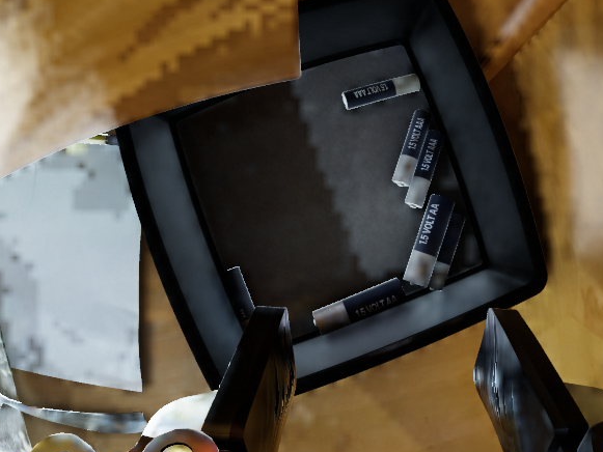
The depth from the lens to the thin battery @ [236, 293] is 193 mm.
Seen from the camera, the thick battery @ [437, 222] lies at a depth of 185 mm.
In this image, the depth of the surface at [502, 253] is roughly 177 mm.
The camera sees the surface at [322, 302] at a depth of 201 mm.
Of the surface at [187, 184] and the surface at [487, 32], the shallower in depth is the surface at [487, 32].
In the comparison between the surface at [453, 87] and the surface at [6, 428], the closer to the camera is the surface at [453, 87].
